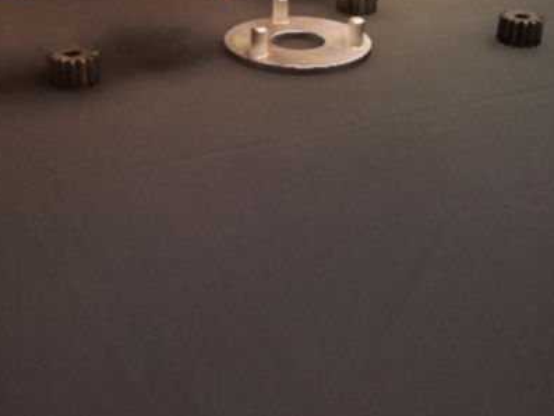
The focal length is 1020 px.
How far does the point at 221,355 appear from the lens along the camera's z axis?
1.789ft

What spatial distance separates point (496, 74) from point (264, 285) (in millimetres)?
404

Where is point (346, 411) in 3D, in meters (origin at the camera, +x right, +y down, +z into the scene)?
(0.035, 0.101, 0.507)

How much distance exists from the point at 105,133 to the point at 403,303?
0.304 metres

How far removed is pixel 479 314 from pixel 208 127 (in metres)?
0.301

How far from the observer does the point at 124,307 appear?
0.582 m

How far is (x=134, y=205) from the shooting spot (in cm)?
68.7

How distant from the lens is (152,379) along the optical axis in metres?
0.527

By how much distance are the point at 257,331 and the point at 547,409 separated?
6.31 inches

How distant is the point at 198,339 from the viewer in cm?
55.7

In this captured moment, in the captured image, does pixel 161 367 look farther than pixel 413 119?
No

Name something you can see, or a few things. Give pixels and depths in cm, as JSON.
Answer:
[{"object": "metal gear", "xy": [515, 25], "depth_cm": 96.4}, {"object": "silver carrier plate", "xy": [337, 46], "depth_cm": 94.3}]

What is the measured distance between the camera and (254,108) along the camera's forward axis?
835mm

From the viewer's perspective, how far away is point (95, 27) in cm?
99.7

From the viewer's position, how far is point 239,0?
3.548 feet

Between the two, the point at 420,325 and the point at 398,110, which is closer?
the point at 420,325

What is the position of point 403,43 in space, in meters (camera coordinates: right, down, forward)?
(0.121, -0.157, 0.977)

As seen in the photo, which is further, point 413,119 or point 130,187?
point 413,119
